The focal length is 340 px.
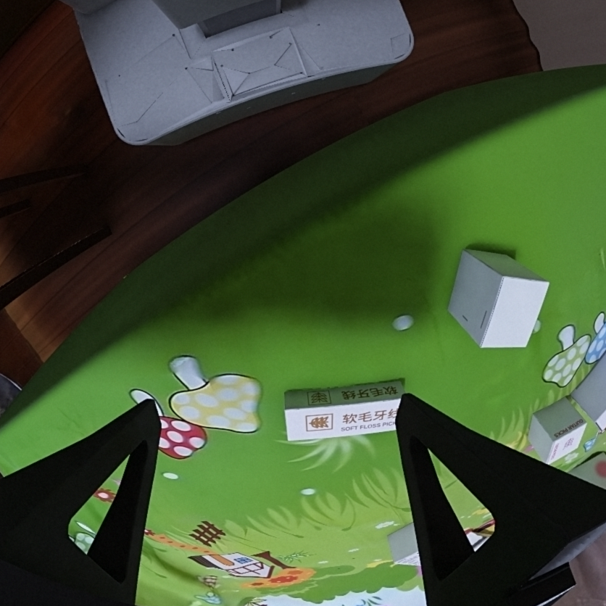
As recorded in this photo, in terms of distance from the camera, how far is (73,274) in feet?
2.520

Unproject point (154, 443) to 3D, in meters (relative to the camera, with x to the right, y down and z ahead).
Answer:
(-0.051, 0.048, 0.100)

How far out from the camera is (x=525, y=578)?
0.125ft

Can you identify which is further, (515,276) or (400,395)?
(400,395)

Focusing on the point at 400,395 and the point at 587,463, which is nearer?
the point at 400,395

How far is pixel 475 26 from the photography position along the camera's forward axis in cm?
55.9

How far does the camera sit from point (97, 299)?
2.648 feet

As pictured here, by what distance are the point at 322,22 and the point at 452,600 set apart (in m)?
0.598

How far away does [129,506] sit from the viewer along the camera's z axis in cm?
8.0

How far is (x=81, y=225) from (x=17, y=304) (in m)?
0.394

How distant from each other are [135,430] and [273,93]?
19.91 inches

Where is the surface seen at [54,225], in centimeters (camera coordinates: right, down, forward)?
(-65.5, -21.4, 70.4)

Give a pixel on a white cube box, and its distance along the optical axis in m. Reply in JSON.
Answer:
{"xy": [510, 303], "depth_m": 0.148}

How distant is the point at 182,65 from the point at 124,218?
44.2cm

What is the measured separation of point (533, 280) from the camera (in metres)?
0.144

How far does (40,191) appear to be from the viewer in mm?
659

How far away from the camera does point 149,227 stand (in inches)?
29.08

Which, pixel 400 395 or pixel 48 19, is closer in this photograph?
pixel 400 395
